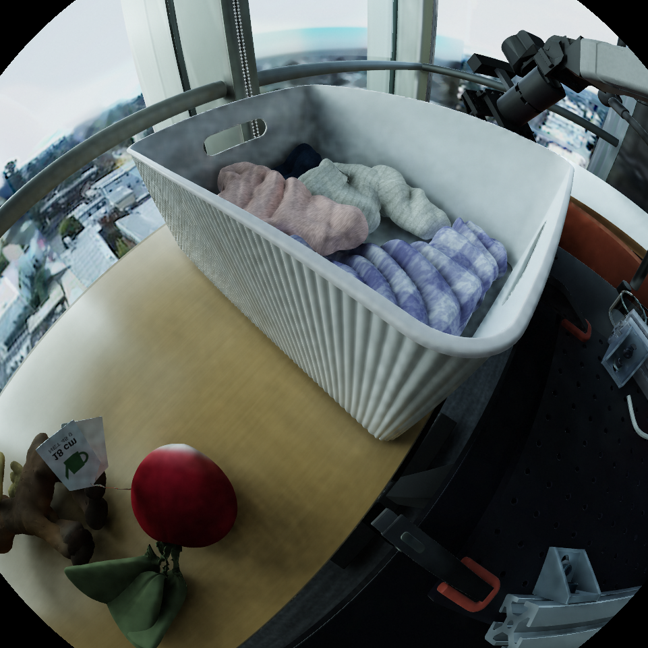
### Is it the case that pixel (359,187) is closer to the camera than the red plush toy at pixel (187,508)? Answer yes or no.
No

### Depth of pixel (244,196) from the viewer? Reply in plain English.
I'd estimate 261 mm.

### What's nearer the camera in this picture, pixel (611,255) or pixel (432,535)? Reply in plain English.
Pixel (432,535) is nearer the lens.

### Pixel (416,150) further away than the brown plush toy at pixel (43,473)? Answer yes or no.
Yes

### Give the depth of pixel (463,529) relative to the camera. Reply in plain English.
Its depth is about 144 mm.

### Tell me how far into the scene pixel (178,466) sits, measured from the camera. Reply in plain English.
Around 132 mm.

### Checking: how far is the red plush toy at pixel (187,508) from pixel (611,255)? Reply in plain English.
Looks like 707 mm.

